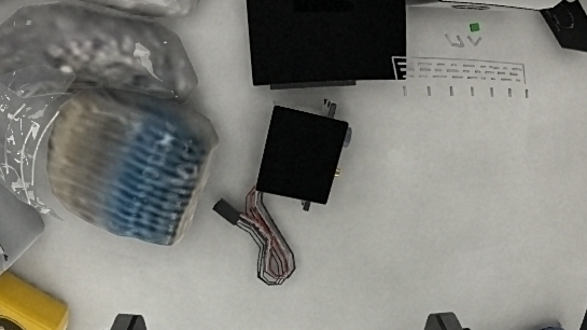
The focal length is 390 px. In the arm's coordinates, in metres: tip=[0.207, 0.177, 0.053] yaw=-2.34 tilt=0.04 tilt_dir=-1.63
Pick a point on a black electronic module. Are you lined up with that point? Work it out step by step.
Black electronic module: pixel (338, 43)
Going straight down, the gripper lands at: (275, 190)
Gap right in the image: about 0.026 m
Gap up in the image: about 0.081 m
Image right, in the arm's axes = (cos(yaw), sin(yaw)) = (cos(-2.34), sin(-2.34)) = (-0.696, -0.718)
Image up, in the arm's axes = (-sin(yaw), cos(yaw)) = (0.718, -0.696)
Move = gap right * image right + gap up * image up = 0.026 * (-0.696, -0.718) + 0.081 * (0.718, -0.696) = (0.040, -0.075) m
Target = tip + move = (0.207, 0.177) + (0.040, -0.075) = (0.247, 0.102) m
Distance to move = sqrt(0.040^2 + (-0.075)^2) = 0.085 m
Lined up (within 0.02 m)? 0.085 >= 0.02, so no
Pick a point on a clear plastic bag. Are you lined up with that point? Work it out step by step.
Clear plastic bag: pixel (41, 36)
Going straight down, the gripper lands at: (275, 190)
Gap right in the image: about -0.118 m
Gap up in the image: about 0.093 m
Image right, in the arm's axes = (cos(yaw), sin(yaw)) = (cos(-2.34), sin(-2.34)) = (-0.696, -0.718)
Image up, in the arm's axes = (-sin(yaw), cos(yaw)) = (0.718, -0.696)
Move = gap right * image right + gap up * image up = -0.118 * (-0.696, -0.718) + 0.093 * (0.718, -0.696) = (0.149, 0.020) m
Target = tip + move = (0.207, 0.177) + (0.149, 0.020) = (0.356, 0.197) m
Distance to move = sqrt(0.149^2 + 0.020^2) = 0.150 m
Lined up (within 0.02 m)? 0.150 >= 0.02, so no
